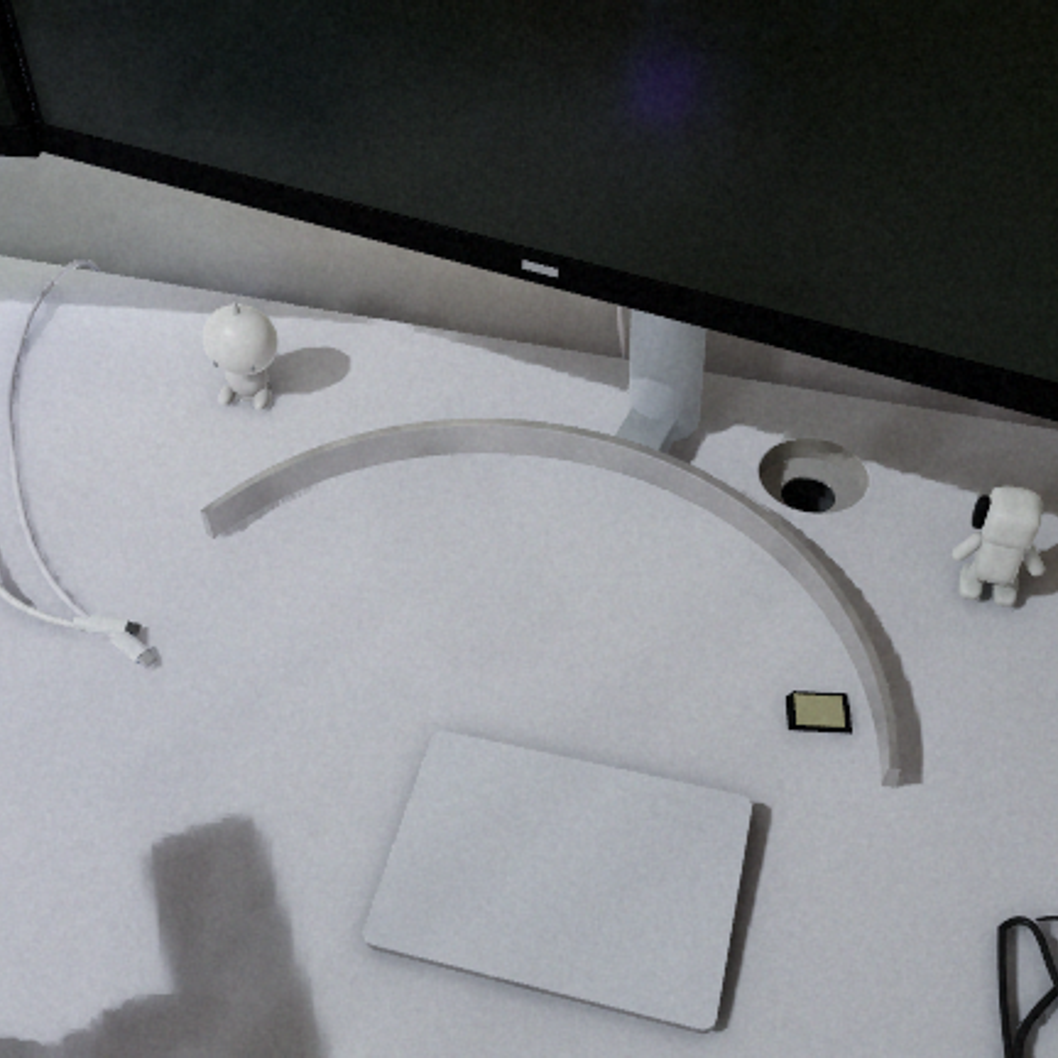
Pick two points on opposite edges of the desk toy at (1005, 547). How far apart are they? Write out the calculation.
Real size ~ 4.1 cm
Edges: (955, 547), (1035, 547)
Size in the image = 1035 - 955 = 80 px
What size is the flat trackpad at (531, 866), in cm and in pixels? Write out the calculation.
Real size ~ 16.0 cm
Edges: (399, 832), (734, 918)
Size in the image = sqrt((734 - 399)**2 + (918 - 832)**2) = 346 px
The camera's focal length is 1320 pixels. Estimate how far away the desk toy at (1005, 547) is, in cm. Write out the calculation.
Distance = focal length * real size / size in the image = 1320 * 4.1 / 80 = 67.6 cm
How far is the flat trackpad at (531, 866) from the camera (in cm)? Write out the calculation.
Distance = focal length * real size / size in the image = 1320 * 16.0 / 346 = 61.0 cm
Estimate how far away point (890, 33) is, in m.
0.475
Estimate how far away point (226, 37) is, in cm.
62.2
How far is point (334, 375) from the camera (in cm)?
88.6
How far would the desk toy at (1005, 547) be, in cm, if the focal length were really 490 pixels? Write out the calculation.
Distance = focal length * real size / size in the image = 490 * 4.1 / 80 = 25.1 cm
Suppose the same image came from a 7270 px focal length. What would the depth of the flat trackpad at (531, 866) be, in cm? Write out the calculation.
Distance = focal length * real size / size in the image = 7270 * 16.0 / 346 = 336.2 cm
